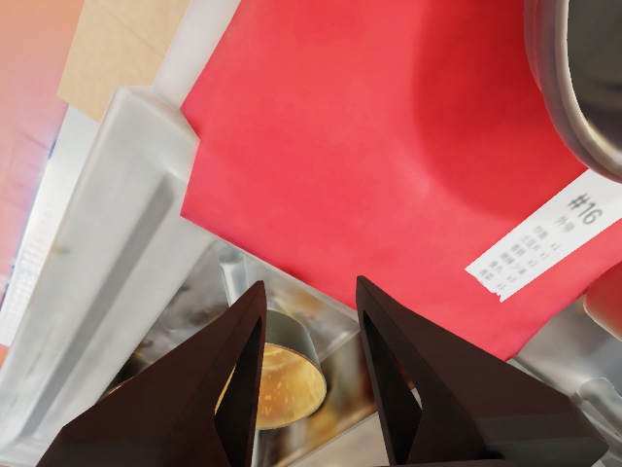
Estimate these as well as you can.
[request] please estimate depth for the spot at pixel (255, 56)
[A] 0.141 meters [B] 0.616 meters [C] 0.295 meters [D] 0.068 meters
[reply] [A]
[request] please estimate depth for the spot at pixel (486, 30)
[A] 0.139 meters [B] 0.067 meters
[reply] [A]
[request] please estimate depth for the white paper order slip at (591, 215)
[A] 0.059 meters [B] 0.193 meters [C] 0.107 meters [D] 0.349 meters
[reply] [B]
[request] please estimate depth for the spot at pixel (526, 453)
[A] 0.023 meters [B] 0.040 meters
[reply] [B]
